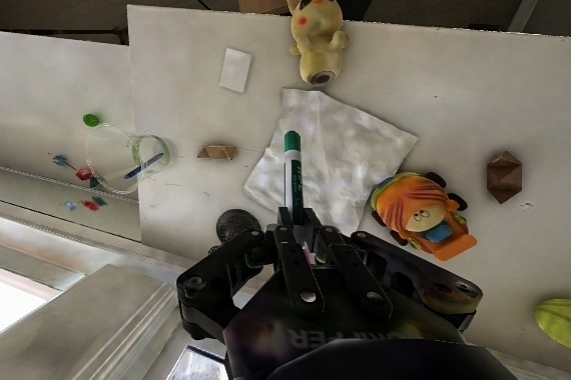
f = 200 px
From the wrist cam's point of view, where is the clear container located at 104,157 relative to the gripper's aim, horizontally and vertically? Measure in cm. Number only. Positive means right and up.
(-26.4, 2.9)

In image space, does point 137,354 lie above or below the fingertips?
below

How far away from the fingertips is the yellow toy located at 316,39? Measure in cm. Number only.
21.8

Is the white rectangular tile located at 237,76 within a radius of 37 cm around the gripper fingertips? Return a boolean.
true

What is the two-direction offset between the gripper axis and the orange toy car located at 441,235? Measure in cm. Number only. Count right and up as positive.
(20.3, -5.8)

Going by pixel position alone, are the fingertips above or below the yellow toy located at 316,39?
below

